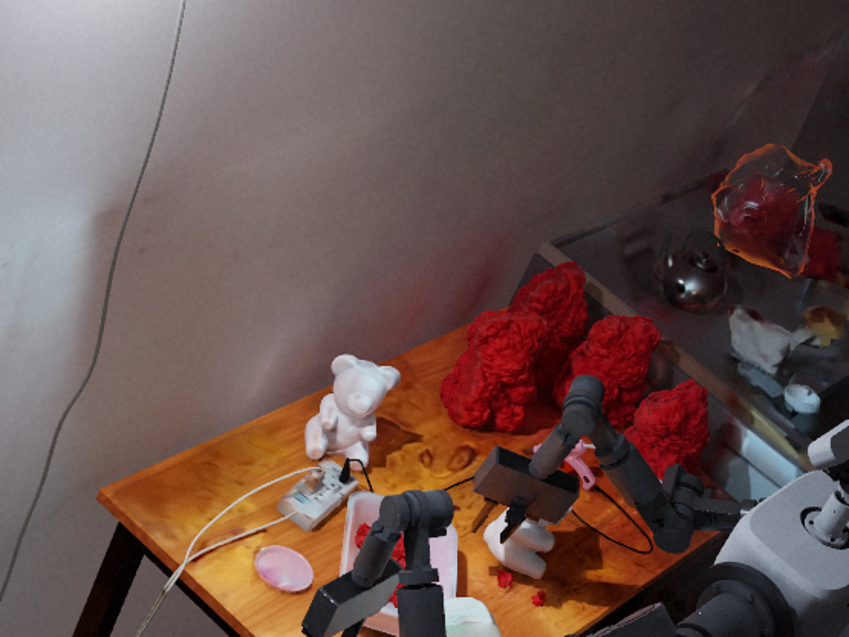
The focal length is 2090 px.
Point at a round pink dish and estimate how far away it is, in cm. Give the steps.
Location: (285, 576)
Edge pixels: (255, 555), (311, 583)
Apparent span = √((311 − 255)² + (583 − 555)²) = 63 px
True span ≈ 10.7 cm
Distance = focal length × true span ÷ apparent span = 2090 × 10.7 ÷ 63 = 355.0 cm
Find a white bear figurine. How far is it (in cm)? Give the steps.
Location: (360, 394)
Edge pixels: (321, 400), (376, 422)
Apparent span = √((376 − 321)² + (422 − 400)²) = 59 px
True span ≈ 10.8 cm
Distance = focal length × true span ÷ apparent span = 2090 × 10.8 ÷ 59 = 382.6 cm
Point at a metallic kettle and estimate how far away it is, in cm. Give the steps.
Location: (683, 282)
Edge pixels: (653, 270), (723, 273)
Apparent span = √((723 − 653)² + (273 − 270)²) = 70 px
True span ≈ 15.3 cm
Distance = focal length × true span ÷ apparent span = 2090 × 15.3 ÷ 70 = 456.8 cm
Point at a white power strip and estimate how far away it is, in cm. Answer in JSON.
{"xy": [291, 499], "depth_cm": 369.5}
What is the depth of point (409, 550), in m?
3.183
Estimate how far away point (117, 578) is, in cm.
368.8
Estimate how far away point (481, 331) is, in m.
4.023
